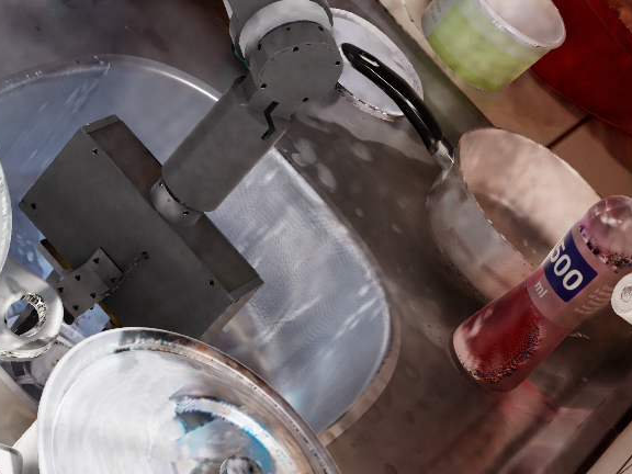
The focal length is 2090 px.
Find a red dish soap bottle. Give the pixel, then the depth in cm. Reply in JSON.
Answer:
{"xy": [560, 306], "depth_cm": 156.3}

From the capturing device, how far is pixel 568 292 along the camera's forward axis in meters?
1.553

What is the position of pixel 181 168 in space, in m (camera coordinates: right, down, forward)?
(-0.088, -0.045, 1.362)

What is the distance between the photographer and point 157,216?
4.532 ft

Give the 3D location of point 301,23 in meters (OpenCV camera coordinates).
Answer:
(-0.009, -0.134, 1.310)

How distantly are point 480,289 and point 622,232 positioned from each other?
17.4 cm

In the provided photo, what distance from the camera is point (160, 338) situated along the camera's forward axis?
117.4 cm

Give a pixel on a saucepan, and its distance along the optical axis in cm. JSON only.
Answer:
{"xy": [504, 207], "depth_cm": 180.7}

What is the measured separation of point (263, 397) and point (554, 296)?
413 mm

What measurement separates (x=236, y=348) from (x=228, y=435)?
21.43 inches

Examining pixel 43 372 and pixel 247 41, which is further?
pixel 43 372

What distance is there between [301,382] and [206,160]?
353mm

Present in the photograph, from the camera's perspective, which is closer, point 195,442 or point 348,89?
point 195,442

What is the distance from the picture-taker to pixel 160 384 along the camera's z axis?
1126 millimetres

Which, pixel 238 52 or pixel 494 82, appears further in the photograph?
pixel 494 82

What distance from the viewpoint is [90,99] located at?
5.284ft

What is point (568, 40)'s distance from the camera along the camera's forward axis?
198.4 cm

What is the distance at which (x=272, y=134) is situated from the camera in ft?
4.384

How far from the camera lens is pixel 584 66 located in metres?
1.991
